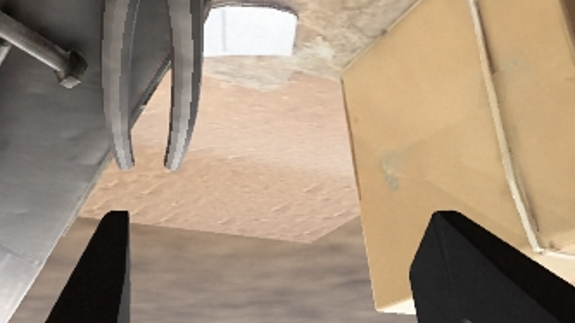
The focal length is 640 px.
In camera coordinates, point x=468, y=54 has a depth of 1.30 metres.
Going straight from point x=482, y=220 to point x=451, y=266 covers 1.17 metres.
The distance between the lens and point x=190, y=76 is 0.18 metres.
